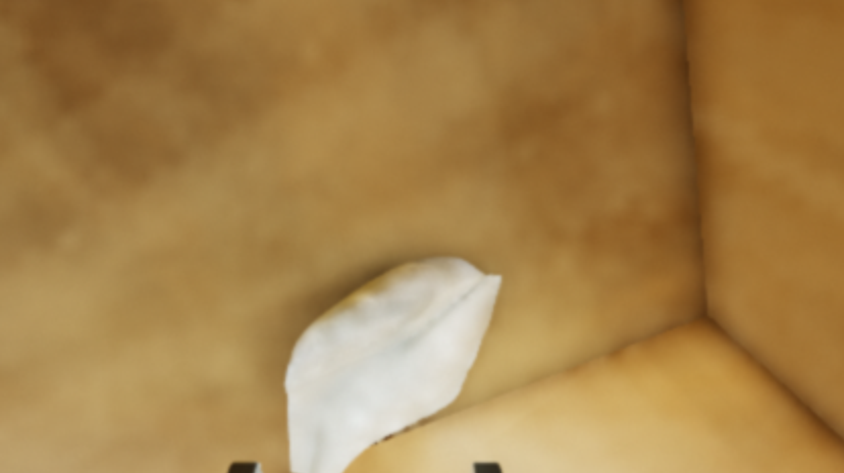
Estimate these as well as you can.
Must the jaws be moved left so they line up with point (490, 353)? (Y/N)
N.
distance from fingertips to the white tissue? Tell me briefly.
Around 1.0 in, I'd say.
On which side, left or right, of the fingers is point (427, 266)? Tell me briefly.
Looks like right.
